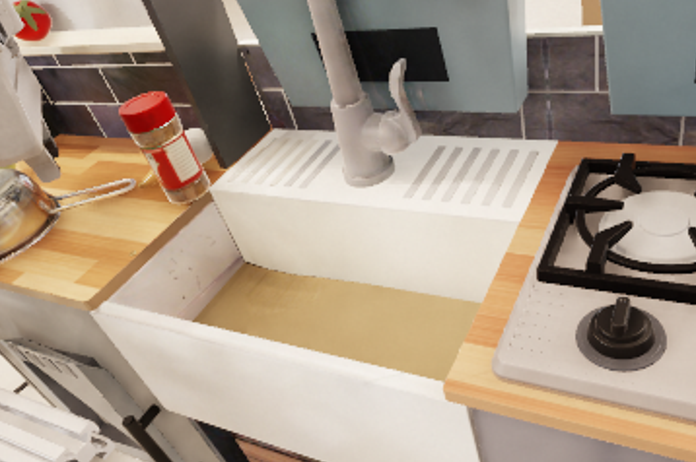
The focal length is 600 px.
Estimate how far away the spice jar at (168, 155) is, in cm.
58.5
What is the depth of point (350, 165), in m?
0.532
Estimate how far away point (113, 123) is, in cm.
72.4
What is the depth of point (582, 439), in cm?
33.3
